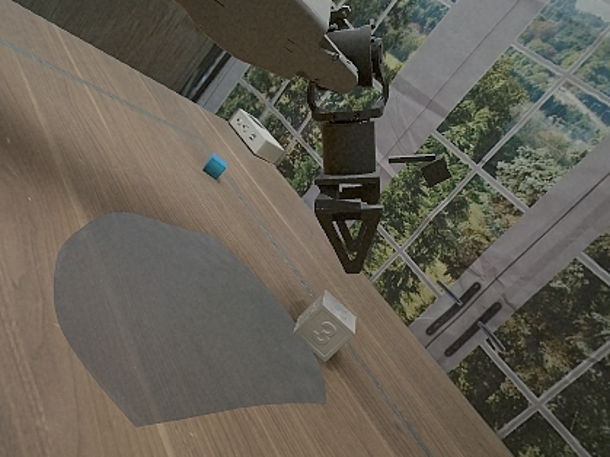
Operator: From this vantage point, how far off is the white block near x=341, y=318? A rough figure will do.
Robot: approx. 0.59 m
Operator: Let me check the distance from the white block near x=341, y=318 to the spot at pixel x=369, y=402. A rough figure will do.
Robot: approx. 0.10 m
Operator: Camera distance of the white box near x=259, y=137? A rough figure will do.
Robot: approx. 1.16 m
Operator: the translucent plastic sheet near x=162, y=358 or the spot at pixel x=156, y=144 nearer to camera
Robot: the translucent plastic sheet near x=162, y=358
Operator: Where along the depth axis is the spot at pixel x=379, y=121, counting from the camera? A rough figure will do.
Robot: approx. 1.07 m
